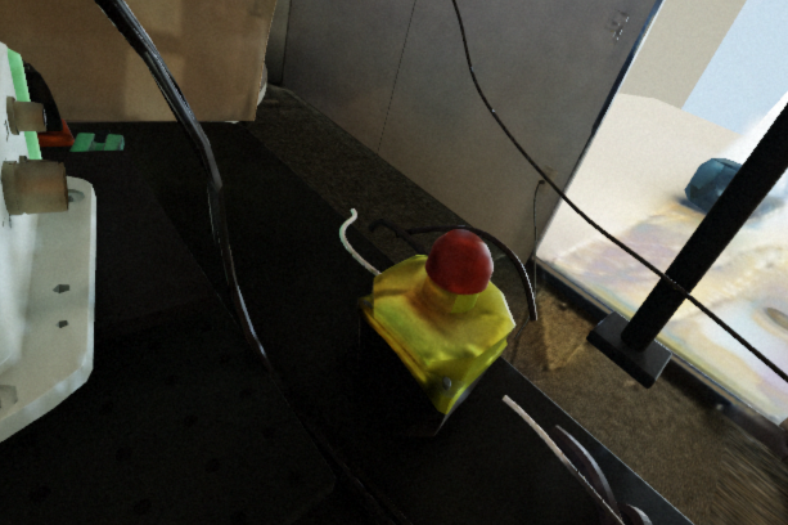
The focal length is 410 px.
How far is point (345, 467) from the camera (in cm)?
19.3
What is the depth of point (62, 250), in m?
0.198
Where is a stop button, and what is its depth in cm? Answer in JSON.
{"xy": [420, 333], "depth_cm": 20.5}
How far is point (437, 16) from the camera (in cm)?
211.4
